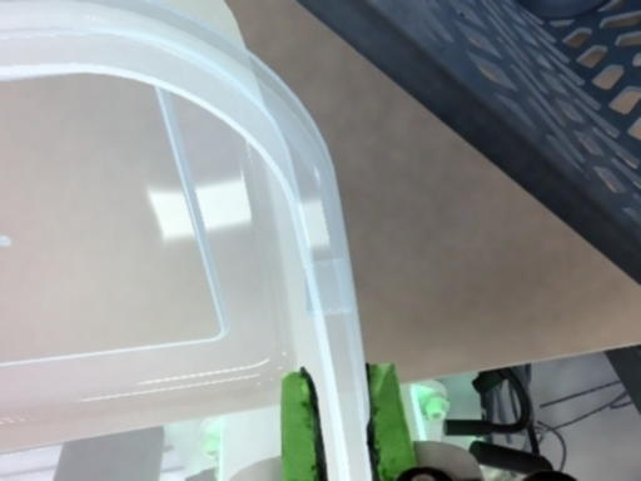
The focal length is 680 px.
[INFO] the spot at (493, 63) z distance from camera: 12 centimetres
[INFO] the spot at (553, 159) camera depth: 11 centimetres
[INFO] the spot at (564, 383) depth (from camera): 167 centimetres
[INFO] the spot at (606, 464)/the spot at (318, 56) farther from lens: The spot at (606, 464)
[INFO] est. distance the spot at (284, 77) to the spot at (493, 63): 12 centimetres
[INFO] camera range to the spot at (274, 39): 22 centimetres
